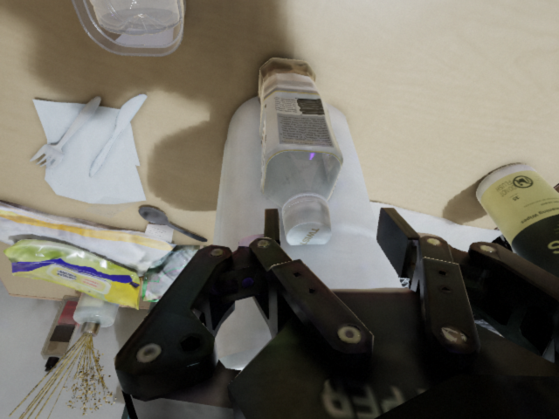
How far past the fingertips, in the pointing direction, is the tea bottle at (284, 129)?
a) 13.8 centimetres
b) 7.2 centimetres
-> b)
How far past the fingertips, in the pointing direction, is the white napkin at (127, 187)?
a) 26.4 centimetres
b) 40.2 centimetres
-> a)
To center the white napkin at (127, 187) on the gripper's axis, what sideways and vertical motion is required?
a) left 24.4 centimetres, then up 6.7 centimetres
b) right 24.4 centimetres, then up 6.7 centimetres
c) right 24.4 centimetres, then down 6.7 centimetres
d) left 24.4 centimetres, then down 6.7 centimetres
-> d)
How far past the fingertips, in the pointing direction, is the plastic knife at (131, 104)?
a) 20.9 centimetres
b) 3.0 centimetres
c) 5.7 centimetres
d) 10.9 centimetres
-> a)
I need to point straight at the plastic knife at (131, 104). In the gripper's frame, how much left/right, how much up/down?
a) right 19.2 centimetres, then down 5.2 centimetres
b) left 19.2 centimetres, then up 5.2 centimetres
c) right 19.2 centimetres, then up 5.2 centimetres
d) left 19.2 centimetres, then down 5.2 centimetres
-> b)
